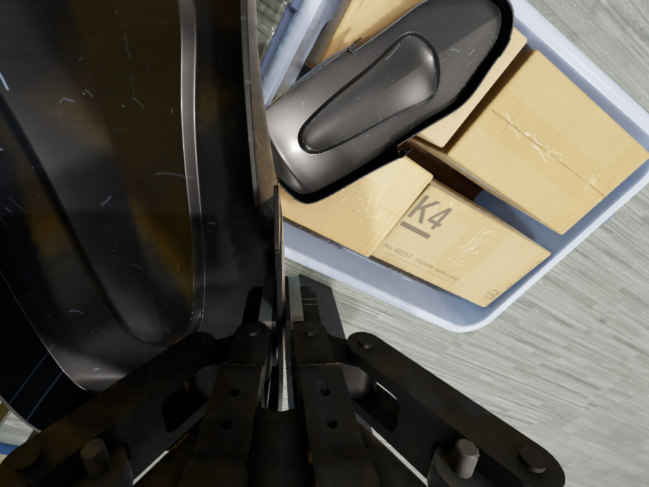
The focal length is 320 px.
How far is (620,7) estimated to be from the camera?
0.931 metres

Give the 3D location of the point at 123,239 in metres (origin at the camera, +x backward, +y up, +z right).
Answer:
(-0.144, 0.002, -0.099)

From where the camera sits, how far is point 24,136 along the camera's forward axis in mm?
112

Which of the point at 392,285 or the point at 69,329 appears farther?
the point at 392,285

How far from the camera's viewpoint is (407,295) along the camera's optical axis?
644 mm

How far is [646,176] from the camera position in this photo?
1.841ft

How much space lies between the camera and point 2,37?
0.317ft

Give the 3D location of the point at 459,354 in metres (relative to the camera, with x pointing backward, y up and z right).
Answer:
(-1.542, -0.502, 0.594)

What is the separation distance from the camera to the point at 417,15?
38.0 centimetres

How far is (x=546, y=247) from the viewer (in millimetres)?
633

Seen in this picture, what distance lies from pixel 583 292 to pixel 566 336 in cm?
25.2

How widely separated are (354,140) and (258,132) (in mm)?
359

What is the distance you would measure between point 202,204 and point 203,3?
0.074 meters

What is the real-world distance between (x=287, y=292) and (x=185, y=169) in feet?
0.222

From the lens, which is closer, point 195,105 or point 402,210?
point 195,105

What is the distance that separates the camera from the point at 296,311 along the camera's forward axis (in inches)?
4.88

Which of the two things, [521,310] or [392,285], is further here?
[521,310]
